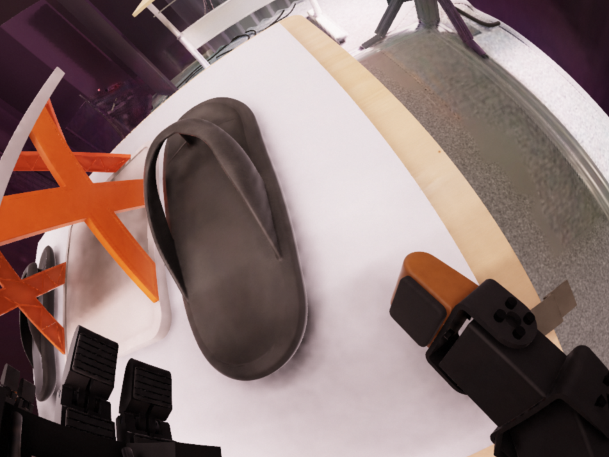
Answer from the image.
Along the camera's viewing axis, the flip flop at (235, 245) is 7 in out.
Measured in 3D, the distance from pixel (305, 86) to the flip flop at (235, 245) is 7 in.
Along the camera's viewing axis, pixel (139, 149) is 13 in out.
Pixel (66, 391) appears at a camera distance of 3 in.
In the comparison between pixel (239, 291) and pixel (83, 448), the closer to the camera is pixel (83, 448).
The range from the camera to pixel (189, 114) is 11 in.
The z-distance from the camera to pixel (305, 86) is 10 in.
